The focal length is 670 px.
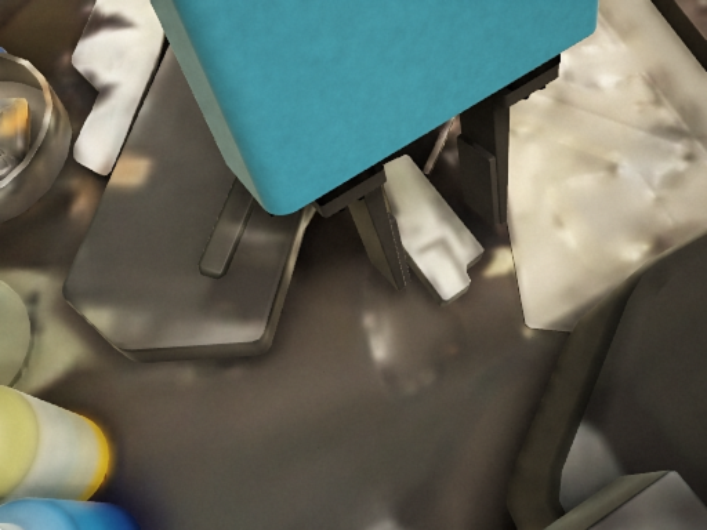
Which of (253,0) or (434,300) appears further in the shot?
(434,300)

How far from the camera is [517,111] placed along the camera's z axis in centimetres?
34.8

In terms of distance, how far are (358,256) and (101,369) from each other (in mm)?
127

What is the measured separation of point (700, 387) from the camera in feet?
0.754

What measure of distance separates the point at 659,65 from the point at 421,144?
0.138 meters

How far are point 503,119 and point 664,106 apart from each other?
0.138 m

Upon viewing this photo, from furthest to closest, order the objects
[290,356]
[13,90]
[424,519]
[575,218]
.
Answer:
[13,90], [575,218], [290,356], [424,519]

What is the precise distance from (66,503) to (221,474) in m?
0.073

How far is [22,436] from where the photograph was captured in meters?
0.213

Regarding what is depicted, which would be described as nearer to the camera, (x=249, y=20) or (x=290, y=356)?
(x=249, y=20)

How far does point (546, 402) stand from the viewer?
28.4 cm

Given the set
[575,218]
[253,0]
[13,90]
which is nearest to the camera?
[253,0]

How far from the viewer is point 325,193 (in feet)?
0.739

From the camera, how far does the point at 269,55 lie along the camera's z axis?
0.585 ft

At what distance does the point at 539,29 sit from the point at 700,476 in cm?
15.8

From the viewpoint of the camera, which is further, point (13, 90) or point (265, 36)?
point (13, 90)

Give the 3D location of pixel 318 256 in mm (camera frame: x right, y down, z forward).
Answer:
(-17, -4, 320)

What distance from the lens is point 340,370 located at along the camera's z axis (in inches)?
11.83

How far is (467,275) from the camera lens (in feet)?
1.007

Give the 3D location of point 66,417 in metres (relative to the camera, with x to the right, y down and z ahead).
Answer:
(-0.108, 0.058, 0.253)

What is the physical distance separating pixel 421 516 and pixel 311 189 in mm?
150

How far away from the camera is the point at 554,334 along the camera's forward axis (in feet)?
1.008

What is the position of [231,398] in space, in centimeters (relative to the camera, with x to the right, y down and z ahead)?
(-5.4, 5.9, 29.6)
